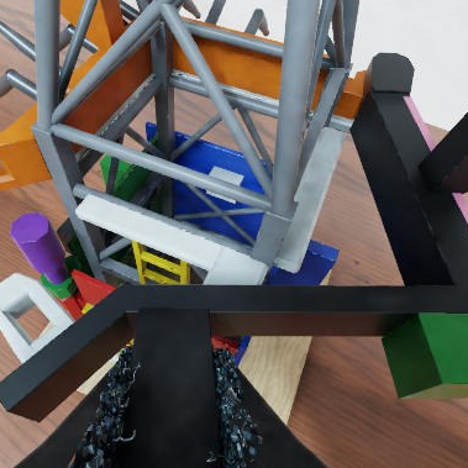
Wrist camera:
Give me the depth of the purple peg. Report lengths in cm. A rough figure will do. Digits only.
14
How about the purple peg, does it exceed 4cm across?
nope
